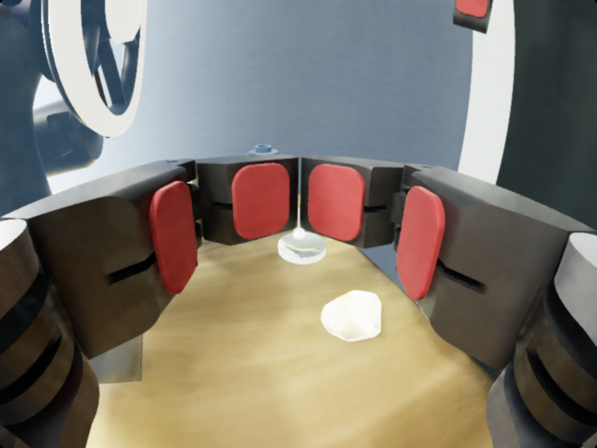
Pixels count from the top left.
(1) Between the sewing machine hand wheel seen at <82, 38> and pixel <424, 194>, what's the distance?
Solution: It comes to 11.7 centimeters.
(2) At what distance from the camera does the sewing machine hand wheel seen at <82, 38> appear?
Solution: It's 4.3 centimeters away.
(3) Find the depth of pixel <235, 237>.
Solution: Somewhere near 11.5 centimeters.
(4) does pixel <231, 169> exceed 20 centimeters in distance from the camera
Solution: nope
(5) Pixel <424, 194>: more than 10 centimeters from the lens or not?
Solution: nope
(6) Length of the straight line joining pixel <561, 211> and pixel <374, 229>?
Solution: It comes to 48.0 centimeters.
